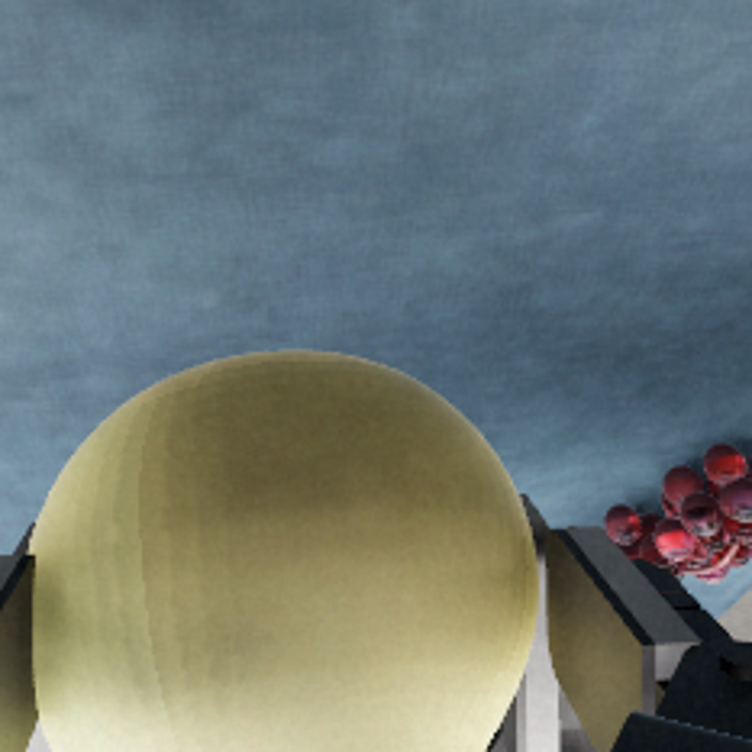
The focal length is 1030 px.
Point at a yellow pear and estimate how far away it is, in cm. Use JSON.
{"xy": [298, 689], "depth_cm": 12.2}
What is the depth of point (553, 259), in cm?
36.0
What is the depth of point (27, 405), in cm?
42.3
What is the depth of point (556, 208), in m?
0.338
